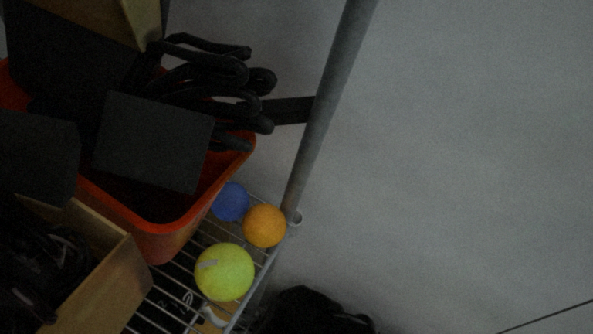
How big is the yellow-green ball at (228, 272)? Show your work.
Actual size: about 8.0 cm
Endpoints: (193, 272), (254, 272)
Apparent size = 254 - 193 = 61 px
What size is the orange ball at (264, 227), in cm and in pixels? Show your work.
Actual size: about 6.4 cm
Endpoints: (264, 203), (264, 248)
Apparent size = 248 - 203 = 45 px
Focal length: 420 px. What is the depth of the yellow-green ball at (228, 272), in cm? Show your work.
Distance from the camera = focal length * actual size / apparent size = 420 * 8.0 / 61 = 55.1 cm
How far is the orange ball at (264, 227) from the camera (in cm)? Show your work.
Distance from the camera = focal length * actual size / apparent size = 420 * 6.4 / 45 = 59.7 cm
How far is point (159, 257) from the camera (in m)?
0.538
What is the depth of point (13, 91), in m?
0.495
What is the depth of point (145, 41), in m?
0.422
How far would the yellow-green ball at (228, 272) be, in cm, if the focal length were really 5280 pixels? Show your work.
Distance from the camera = focal length * actual size / apparent size = 5280 * 8.0 / 61 = 692.5 cm
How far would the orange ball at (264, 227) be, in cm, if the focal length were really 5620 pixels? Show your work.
Distance from the camera = focal length * actual size / apparent size = 5620 * 6.4 / 45 = 799.3 cm
